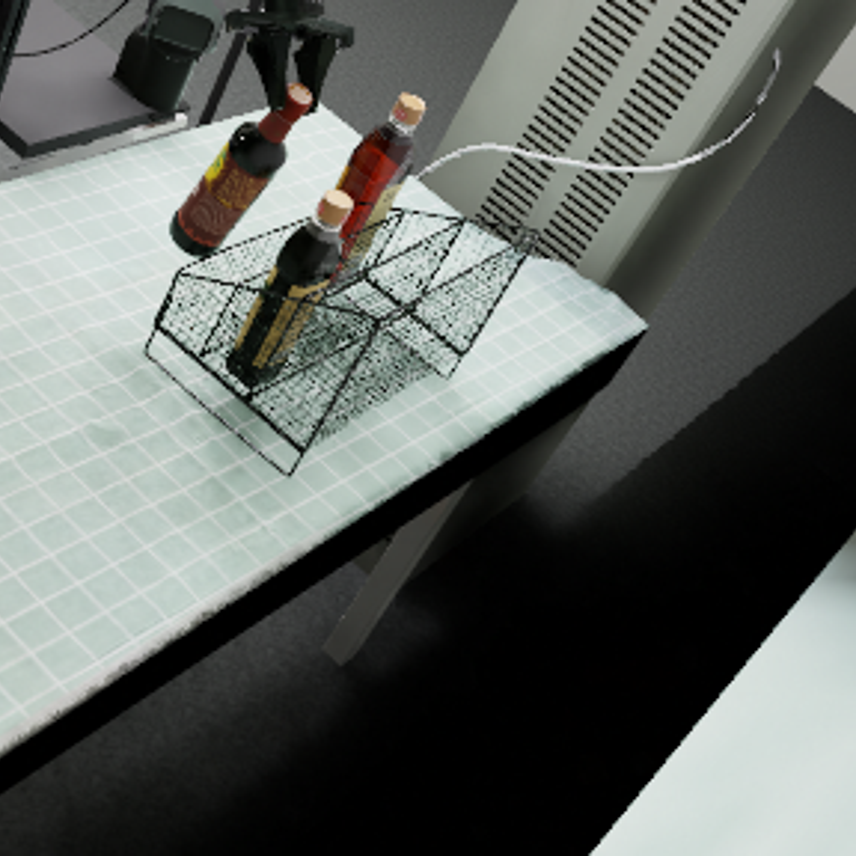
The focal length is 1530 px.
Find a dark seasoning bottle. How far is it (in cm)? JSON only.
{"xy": [313, 251], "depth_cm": 157.4}
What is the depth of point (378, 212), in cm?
182.4
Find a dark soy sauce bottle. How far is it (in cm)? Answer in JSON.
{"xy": [224, 209], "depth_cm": 162.6}
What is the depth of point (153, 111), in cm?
204.5
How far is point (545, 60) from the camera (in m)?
2.224
